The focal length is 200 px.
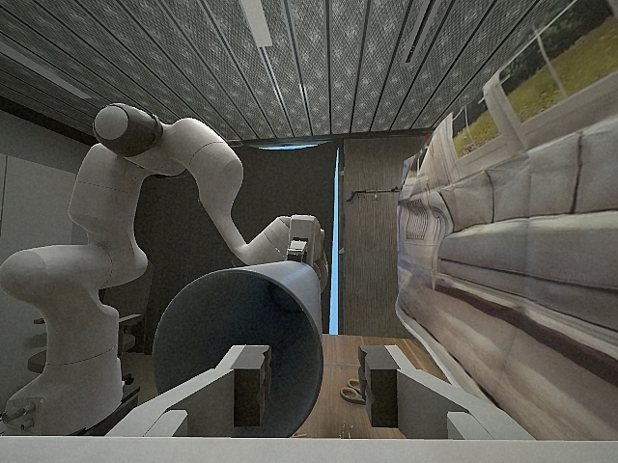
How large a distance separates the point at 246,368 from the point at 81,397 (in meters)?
0.662

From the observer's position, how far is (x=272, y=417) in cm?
11.0

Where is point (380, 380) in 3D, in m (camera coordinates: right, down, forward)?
(0.023, 0.047, 0.062)

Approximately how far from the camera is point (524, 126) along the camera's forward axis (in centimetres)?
42.7

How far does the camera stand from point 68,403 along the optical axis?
40.9 cm

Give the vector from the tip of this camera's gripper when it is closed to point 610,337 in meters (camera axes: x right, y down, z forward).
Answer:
(0.389, 0.084, 0.177)

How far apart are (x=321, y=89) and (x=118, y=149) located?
149.7cm

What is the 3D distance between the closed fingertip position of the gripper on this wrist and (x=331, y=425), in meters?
0.513

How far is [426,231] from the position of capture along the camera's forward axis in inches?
32.59

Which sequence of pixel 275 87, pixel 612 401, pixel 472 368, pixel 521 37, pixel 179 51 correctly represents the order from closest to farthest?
1. pixel 612 401
2. pixel 521 37
3. pixel 472 368
4. pixel 179 51
5. pixel 275 87

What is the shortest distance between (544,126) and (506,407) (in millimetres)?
574

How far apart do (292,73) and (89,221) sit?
56.97 inches

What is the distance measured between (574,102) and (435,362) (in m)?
0.731

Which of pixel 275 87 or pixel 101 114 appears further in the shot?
pixel 275 87

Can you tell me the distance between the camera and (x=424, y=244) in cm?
82.7

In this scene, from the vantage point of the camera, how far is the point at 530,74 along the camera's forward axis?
15.09 inches

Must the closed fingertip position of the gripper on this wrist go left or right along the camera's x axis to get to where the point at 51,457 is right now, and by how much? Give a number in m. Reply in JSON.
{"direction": "left", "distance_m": 0.040}

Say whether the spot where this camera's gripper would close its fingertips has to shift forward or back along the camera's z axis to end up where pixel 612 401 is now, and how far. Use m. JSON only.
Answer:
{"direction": "forward", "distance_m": 0.175}

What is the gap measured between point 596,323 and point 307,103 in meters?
1.861

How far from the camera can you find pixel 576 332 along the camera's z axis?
30.2cm

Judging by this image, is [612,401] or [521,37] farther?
[521,37]

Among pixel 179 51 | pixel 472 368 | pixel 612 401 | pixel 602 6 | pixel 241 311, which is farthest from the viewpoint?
pixel 179 51

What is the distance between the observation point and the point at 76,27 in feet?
3.503

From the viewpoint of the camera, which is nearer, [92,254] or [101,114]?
[101,114]

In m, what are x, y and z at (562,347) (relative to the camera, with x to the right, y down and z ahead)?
(0.415, 0.190, 0.325)

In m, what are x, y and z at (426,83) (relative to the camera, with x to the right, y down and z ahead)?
(0.847, -1.070, 1.436)

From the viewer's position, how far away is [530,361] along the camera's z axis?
388 mm
